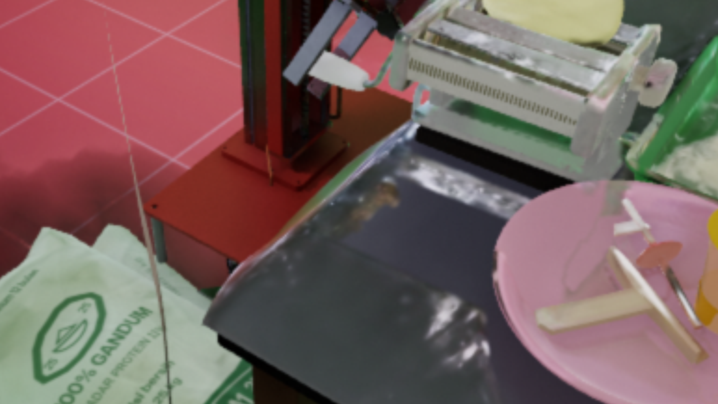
1. Need depth of the silver pasta machine at x=557, y=136 from the camera. (in meters) A rough figure will do. Leave out the unit.
0.8
2. Need depth of the spot at x=244, y=375 from the camera. (in meters) A rough figure will do. Leave out the unit.
1.4
3. Need depth of the spot at x=56, y=321 from the camera. (in meters) A rough figure will do. Leave out the unit.
1.5
